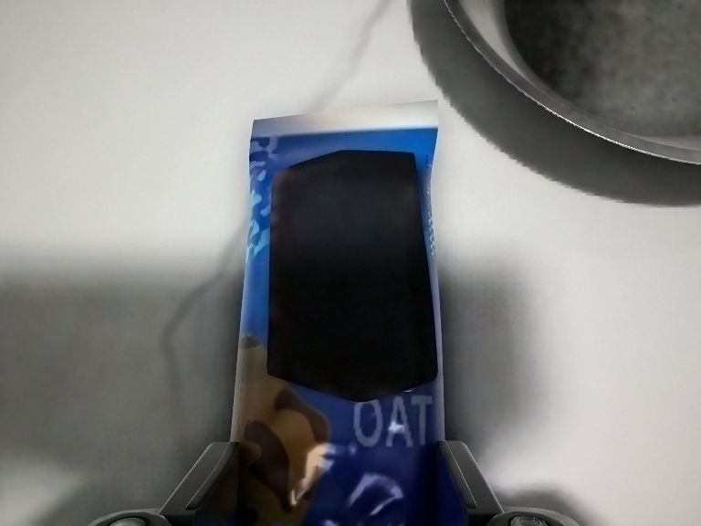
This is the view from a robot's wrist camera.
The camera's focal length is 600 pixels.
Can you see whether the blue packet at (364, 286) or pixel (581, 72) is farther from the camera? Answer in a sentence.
Checking the blue packet at (364, 286) against pixel (581, 72), the farther from the camera turns out to be pixel (581, 72).

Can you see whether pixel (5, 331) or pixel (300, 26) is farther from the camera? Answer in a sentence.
Checking pixel (5, 331) against pixel (300, 26), the farther from the camera turns out to be pixel (300, 26).

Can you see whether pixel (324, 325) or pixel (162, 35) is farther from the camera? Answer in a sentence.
Checking pixel (324, 325) against pixel (162, 35), the farther from the camera turns out to be pixel (162, 35).

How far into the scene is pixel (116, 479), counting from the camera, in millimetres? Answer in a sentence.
The camera sees pixel (116, 479) at a depth of 135mm.

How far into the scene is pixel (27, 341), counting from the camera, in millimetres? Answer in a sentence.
The z-distance from the camera to pixel (27, 341) is 146mm.

